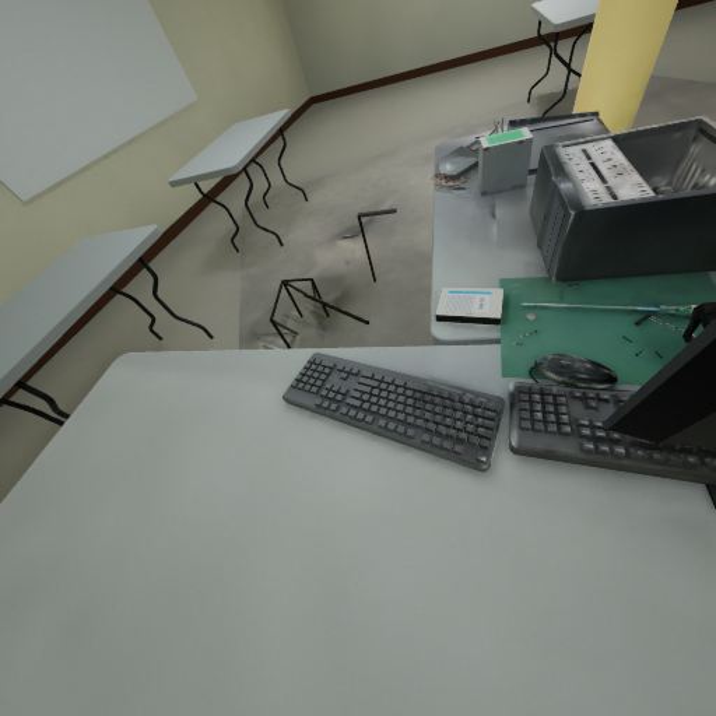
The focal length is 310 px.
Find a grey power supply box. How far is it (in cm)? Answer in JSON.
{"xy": [509, 171], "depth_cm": 98.8}
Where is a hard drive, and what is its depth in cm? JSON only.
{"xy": [471, 304], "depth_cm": 73.0}
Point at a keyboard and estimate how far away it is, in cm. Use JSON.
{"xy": [450, 421], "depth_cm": 56.2}
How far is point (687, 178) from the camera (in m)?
0.756
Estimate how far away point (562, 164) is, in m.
0.726
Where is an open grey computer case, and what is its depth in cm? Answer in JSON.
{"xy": [666, 234], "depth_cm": 60.9}
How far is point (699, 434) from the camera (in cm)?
35.0
